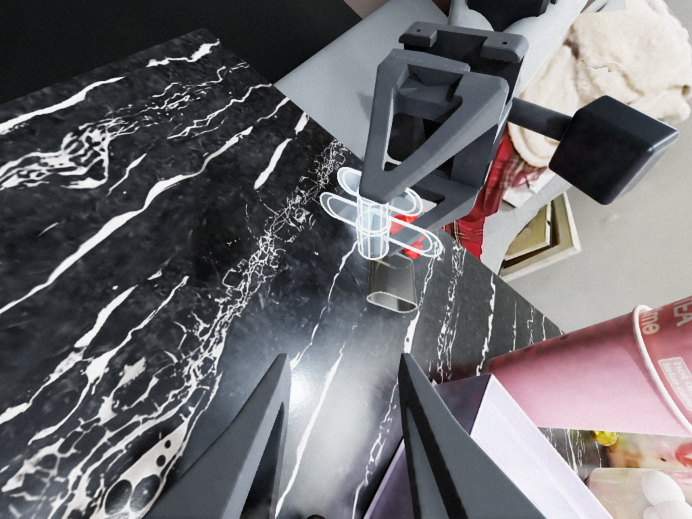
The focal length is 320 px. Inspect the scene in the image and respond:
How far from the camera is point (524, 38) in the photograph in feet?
0.507

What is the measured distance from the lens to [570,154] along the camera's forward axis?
18.2cm

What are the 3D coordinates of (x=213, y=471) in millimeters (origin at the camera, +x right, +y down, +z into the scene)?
(-27, 43, 66)

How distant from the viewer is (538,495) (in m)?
0.266

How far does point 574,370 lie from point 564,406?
3.1 cm

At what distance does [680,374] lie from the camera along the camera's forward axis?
0.189 metres

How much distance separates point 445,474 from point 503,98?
0.506 ft

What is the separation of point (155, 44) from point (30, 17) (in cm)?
34.7

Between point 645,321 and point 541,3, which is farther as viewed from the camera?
point 645,321

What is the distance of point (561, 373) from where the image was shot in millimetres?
246

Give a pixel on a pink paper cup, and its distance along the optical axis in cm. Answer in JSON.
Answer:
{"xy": [613, 361], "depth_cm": 21.8}

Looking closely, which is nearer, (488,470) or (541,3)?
(488,470)

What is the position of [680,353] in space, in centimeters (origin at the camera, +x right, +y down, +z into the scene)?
(19.8, 5.6, 19.0)

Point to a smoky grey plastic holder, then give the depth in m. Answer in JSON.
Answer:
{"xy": [390, 281], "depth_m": 0.271}

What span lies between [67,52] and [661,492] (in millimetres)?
1616

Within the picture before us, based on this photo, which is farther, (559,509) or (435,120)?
(559,509)

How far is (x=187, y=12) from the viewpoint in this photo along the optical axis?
1.402 meters

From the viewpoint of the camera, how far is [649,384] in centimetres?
20.0

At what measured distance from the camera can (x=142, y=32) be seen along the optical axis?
1.223 metres

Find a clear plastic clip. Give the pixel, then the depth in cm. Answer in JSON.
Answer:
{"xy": [378, 226], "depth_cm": 16.6}
